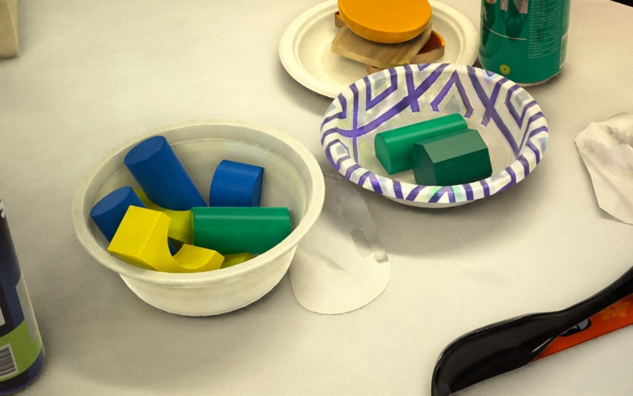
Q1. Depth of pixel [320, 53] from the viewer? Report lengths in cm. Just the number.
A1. 98.6

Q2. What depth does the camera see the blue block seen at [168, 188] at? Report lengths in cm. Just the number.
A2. 79.8

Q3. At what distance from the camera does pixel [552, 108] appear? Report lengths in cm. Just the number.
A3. 91.9

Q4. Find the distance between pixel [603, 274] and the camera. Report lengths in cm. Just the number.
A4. 78.4

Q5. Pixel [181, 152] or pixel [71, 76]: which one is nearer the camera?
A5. pixel [181, 152]

